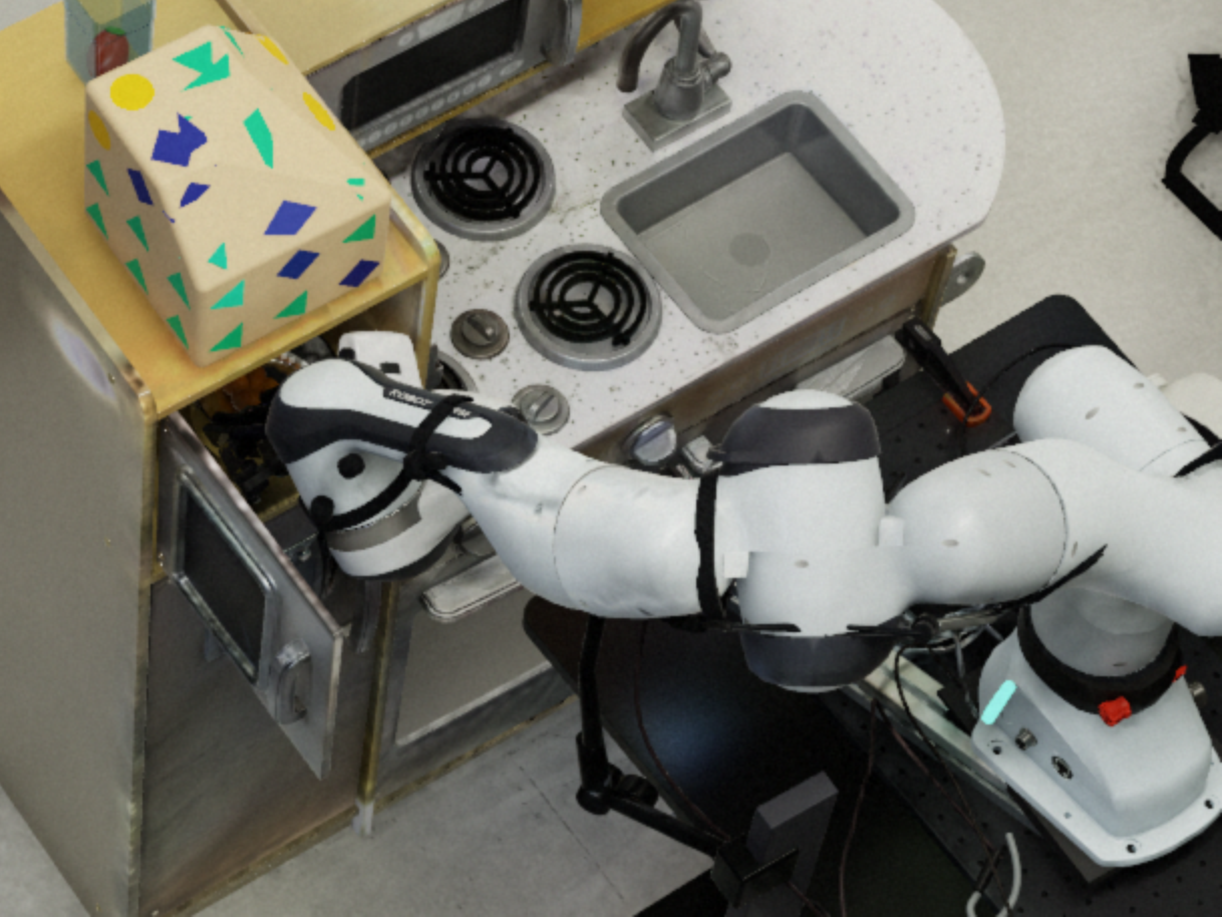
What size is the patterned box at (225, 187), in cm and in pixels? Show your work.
Physical size ≈ 25.1 cm
Endpoints: (133, 60), (314, 308)
Size in the image = √((314 - 133)² + (308 - 60)²) = 307 px
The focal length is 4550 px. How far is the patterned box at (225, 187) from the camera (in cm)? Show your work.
Distance = focal length × physical size / size in the image = 4550 × 25.1 / 307 = 372.0 cm
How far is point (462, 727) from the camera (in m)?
4.460
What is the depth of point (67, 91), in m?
3.740
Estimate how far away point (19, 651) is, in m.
4.221
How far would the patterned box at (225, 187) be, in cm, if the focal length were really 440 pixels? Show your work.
Distance = focal length × physical size / size in the image = 440 × 25.1 / 307 = 36.0 cm
